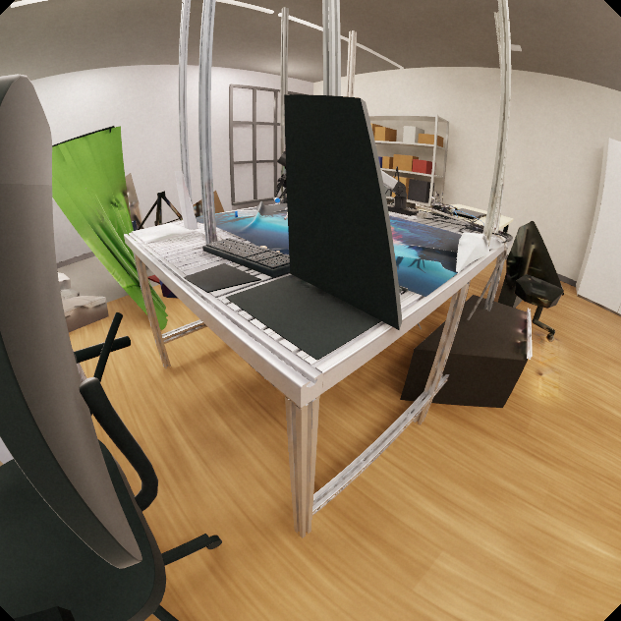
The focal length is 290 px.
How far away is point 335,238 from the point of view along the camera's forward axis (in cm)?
50.6

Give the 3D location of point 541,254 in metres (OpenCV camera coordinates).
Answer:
(1.618, -0.395, 1.593)

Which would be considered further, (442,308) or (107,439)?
(442,308)

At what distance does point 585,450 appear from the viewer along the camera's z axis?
0.881 metres

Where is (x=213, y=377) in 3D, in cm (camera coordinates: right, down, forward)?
(-49.7, 34.6, 143.2)

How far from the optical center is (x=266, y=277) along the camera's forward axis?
662mm

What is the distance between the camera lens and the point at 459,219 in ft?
4.177

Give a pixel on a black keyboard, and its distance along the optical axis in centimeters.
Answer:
[251, 260], 70.1 centimeters

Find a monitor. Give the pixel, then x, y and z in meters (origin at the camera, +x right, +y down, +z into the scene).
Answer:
(323, 219), at (0.024, -0.163, 0.511)

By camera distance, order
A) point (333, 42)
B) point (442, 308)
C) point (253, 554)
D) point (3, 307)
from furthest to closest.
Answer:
1. point (442, 308)
2. point (253, 554)
3. point (333, 42)
4. point (3, 307)

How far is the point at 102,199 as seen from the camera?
2.010m

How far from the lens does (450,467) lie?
96.9cm

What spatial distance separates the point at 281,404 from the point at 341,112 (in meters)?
1.182

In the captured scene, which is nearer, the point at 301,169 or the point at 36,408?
the point at 36,408

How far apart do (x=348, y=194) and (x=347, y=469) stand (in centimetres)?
76.7

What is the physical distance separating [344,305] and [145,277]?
1082mm

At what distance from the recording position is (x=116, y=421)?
0.363 meters

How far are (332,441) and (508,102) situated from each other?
1413 mm

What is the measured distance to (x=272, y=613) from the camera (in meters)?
0.516
